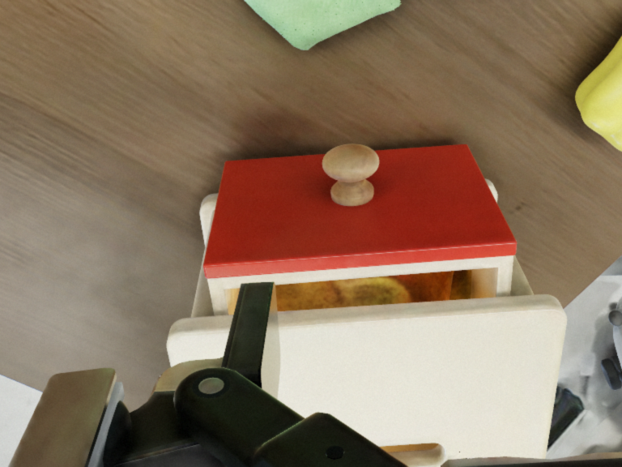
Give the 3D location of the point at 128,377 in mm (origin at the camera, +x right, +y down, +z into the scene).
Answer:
(-107, 84, 412)

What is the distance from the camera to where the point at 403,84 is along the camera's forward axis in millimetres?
321

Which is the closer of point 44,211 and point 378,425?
point 378,425

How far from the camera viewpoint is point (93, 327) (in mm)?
392

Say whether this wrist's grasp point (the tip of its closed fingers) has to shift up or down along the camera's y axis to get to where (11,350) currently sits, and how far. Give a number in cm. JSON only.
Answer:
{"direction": "down", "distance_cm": 5.3}

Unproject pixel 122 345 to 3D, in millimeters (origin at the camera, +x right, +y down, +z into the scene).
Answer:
(-106, 63, 399)

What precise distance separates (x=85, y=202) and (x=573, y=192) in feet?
0.810

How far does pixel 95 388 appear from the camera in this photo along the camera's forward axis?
0.106 m

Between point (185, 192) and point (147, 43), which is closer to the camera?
point (147, 43)

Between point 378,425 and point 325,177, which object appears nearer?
point 378,425

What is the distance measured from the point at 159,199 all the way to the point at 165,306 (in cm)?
6.7

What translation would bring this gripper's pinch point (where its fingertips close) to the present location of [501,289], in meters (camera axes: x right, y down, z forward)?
(0.037, 0.009, 0.093)

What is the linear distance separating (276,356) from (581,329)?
1280mm

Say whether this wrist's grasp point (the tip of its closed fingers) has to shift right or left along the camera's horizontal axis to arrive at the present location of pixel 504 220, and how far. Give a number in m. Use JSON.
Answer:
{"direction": "right", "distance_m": 0.038}

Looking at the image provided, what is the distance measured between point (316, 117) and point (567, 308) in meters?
1.084

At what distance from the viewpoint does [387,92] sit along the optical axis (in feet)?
1.059

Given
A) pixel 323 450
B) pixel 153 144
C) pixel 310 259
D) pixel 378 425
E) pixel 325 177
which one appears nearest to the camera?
pixel 323 450

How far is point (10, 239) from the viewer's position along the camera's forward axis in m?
0.361

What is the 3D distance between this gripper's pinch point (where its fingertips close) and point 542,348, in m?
0.111

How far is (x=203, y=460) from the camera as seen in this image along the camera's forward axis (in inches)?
4.34

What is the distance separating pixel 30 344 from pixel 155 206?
0.118 metres

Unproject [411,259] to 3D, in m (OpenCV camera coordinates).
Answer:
(0.037, 0.009, 0.253)

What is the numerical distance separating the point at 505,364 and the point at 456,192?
0.072 m

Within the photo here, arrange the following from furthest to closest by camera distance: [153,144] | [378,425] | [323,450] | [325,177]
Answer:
[153,144] > [325,177] > [378,425] > [323,450]

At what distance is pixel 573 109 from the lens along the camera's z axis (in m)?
0.328

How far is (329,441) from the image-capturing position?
9.2 cm

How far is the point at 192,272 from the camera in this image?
0.374m
